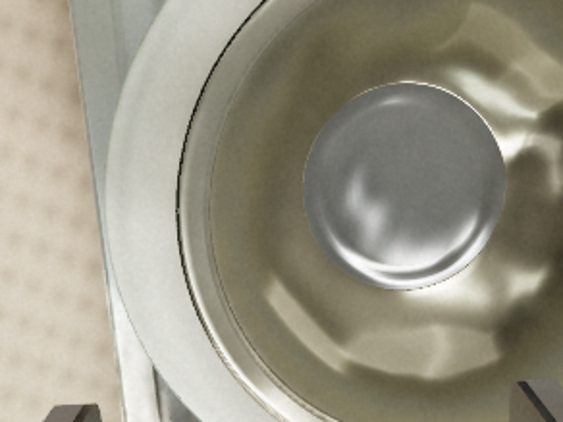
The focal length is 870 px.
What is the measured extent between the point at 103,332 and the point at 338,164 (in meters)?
0.088

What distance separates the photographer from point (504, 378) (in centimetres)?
24.7

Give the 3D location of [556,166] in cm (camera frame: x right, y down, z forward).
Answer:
(8.2, -1.3, 25.8)

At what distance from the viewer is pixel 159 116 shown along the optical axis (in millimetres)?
238

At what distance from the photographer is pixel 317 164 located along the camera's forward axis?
25.7 centimetres

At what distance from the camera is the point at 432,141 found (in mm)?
259

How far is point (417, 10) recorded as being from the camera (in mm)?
242

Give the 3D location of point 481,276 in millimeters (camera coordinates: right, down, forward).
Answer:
(62, 20, 266)

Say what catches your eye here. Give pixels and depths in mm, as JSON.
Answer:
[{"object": "small steel bowl", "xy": [484, 70], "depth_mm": 254}]

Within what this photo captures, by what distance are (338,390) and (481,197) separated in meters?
0.075

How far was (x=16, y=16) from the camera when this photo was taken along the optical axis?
0.820 feet

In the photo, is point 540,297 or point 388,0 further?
point 540,297

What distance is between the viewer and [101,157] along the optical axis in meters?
0.238

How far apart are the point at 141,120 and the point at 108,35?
24 millimetres

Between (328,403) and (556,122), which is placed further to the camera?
(556,122)

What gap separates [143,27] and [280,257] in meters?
0.075

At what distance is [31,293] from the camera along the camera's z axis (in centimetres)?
26.0

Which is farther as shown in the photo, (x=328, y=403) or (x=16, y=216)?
(x=16, y=216)
